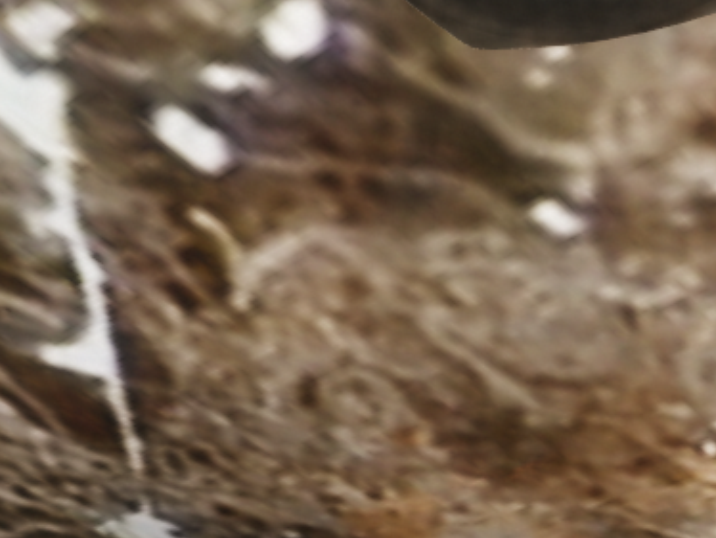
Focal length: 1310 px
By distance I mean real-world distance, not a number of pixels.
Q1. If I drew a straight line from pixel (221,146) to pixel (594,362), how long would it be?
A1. 3 cm

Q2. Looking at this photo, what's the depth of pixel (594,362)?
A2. 9 cm

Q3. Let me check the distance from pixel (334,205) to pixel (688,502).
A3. 4 cm

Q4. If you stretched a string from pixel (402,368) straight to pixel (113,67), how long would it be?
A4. 3 cm

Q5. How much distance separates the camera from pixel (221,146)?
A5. 8 cm

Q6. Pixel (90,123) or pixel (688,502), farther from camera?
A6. pixel (688,502)

